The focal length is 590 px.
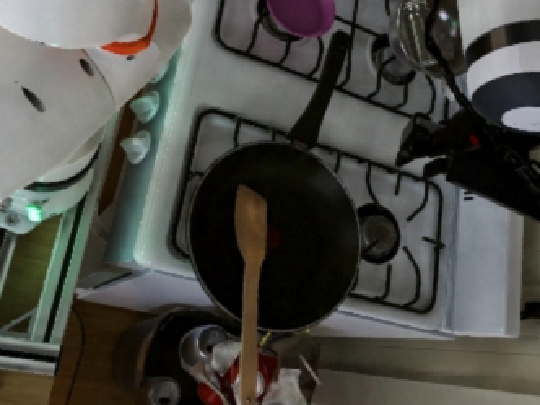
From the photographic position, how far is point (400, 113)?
1.040 m

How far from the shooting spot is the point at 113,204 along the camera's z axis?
108.6 centimetres

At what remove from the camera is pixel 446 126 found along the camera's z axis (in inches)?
27.40

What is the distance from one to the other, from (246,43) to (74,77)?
22.57 inches

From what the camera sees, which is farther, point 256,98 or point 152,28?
point 256,98

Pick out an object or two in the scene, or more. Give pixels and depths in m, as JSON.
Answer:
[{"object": "black frying pan", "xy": [321, 225], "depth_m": 0.892}, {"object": "purple bowl", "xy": [316, 15], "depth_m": 0.968}, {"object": "wooden utensil", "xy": [254, 249], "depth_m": 0.818}]

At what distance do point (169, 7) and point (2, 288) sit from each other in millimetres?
457

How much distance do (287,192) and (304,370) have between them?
0.443m

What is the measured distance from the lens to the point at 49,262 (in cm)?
79.7

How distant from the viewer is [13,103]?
1.333ft

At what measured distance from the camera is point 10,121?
1.335 ft

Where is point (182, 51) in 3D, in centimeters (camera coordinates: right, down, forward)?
(-13.6, -23.6, 91.4)

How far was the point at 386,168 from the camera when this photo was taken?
100.6 cm

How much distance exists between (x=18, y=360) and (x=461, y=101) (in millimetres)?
609

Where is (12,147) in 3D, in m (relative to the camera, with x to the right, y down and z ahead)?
(-0.179, -0.039, 0.412)

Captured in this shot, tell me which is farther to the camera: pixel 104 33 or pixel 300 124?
pixel 300 124

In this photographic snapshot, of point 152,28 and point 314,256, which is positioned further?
point 314,256

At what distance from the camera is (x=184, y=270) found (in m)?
0.830
